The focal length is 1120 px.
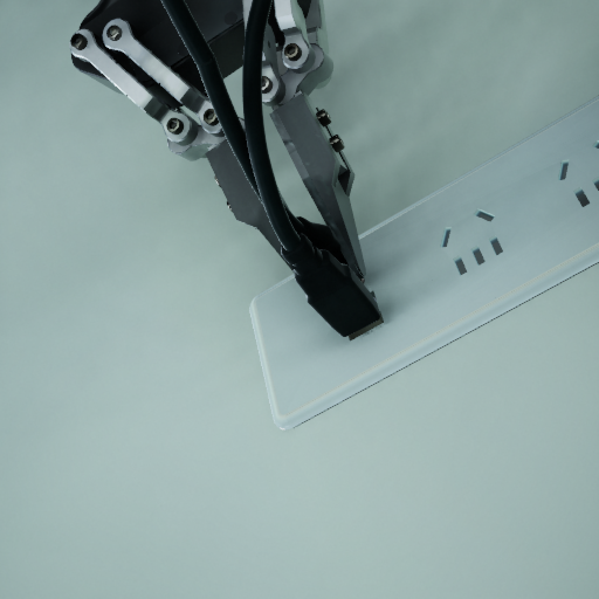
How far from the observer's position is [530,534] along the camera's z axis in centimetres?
29.0

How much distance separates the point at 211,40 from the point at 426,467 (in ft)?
0.510

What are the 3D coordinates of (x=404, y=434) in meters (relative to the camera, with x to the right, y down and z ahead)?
(0.031, 0.040, 0.329)

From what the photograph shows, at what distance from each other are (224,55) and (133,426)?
5.19 inches

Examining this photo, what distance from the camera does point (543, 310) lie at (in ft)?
1.075

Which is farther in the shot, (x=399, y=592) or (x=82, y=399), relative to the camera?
(x=82, y=399)

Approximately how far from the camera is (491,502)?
0.301m

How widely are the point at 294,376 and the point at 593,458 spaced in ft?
0.346

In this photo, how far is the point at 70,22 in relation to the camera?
23.69 inches

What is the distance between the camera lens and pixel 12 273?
1.616 feet

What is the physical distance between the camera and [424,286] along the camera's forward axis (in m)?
0.353

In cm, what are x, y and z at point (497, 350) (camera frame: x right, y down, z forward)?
(5.8, 1.5, 32.8)

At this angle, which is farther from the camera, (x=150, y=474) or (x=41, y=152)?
(x=41, y=152)

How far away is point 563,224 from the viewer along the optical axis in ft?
1.106

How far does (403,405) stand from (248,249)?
10.6 cm

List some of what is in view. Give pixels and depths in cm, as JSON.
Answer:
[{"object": "black usb cable", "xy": [255, 146], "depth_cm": 31.3}, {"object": "usb cable plug", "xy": [329, 277], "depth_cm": 33.4}]

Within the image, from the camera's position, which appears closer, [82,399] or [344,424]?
[344,424]

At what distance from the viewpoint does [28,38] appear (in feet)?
2.031
